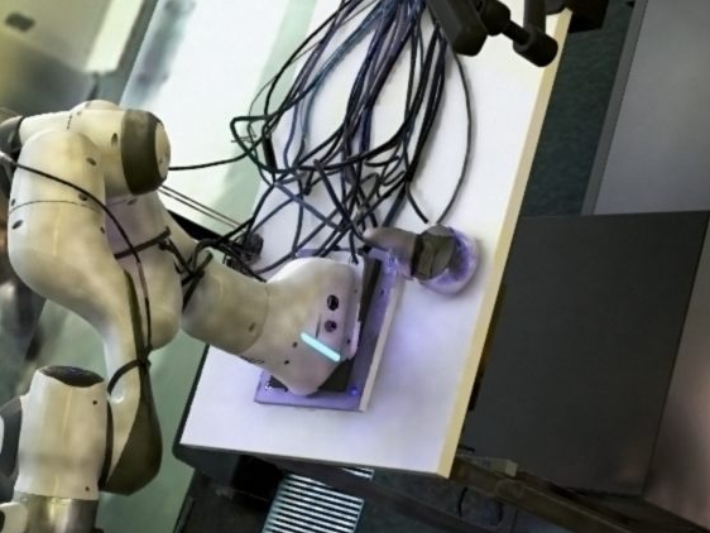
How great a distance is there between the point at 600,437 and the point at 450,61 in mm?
662

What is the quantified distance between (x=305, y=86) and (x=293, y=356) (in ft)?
1.921

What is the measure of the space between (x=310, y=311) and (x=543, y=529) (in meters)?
0.818

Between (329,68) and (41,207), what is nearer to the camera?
(41,207)

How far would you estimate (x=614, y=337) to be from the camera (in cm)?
296.3

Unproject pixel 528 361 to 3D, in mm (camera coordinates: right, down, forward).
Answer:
(297, 163, 3087)

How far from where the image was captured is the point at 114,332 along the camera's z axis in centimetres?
200.6

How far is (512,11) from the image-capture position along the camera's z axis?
2.661 metres

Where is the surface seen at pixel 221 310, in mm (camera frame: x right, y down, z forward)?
(-185, 60, 2501)

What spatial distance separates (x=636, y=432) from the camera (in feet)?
9.368

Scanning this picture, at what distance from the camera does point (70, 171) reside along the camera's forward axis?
79.72 inches

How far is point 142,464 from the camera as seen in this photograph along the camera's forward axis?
193.9 cm

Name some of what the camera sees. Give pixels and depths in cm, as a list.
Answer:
- hand controller (417,254): 253.9 cm

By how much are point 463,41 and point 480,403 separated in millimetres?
1548

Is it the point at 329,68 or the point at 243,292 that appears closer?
the point at 243,292

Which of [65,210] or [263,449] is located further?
[263,449]

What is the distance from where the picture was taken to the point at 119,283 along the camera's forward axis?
6.616ft

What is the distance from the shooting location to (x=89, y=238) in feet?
6.587
